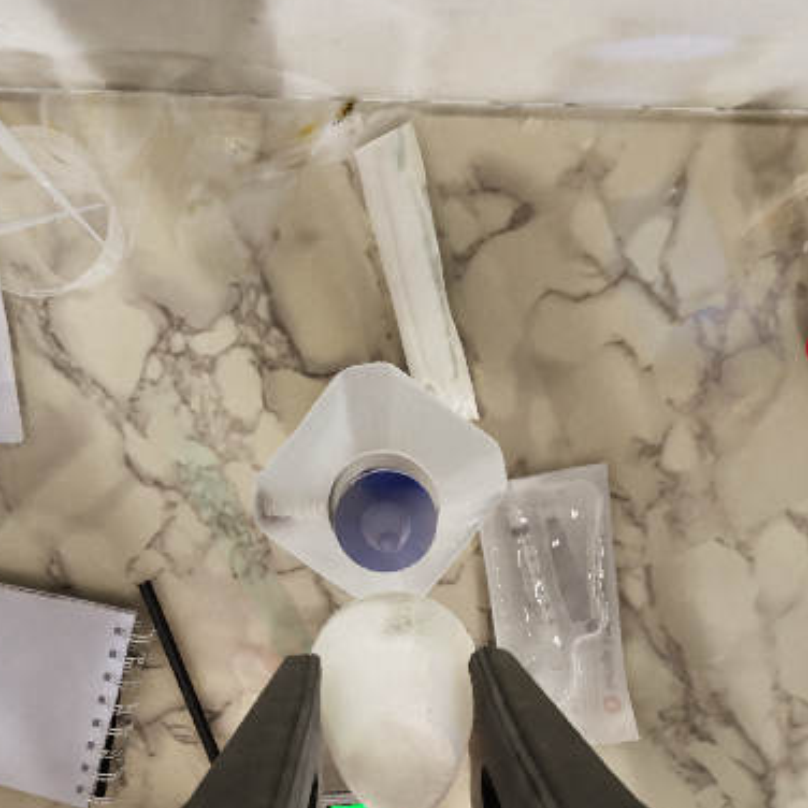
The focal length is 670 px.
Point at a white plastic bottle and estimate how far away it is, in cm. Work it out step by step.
Pixel: (379, 430)
Edges: (315, 569), (444, 404)
Size in the image = √((444 − 315)² + (569 − 404)²) = 209 px
Real size ≈ 5.8 cm
Depth = focal length × real size ÷ size in the image = 670 × 5.8 ÷ 209 = 18.6 cm
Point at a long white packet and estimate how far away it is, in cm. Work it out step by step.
Pixel: (411, 239)
Edges: (387, 282), (442, 270)
Size in the image = √((442 − 387)² + (282 − 270)²) = 56 px
Real size ≈ 2.8 cm
Depth = focal length × real size ÷ size in the image = 670 × 2.8 ÷ 56 = 33.5 cm
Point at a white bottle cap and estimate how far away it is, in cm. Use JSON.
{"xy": [381, 697], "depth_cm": 8.0}
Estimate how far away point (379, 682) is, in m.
0.082
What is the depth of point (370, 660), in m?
0.086
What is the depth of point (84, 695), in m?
0.348
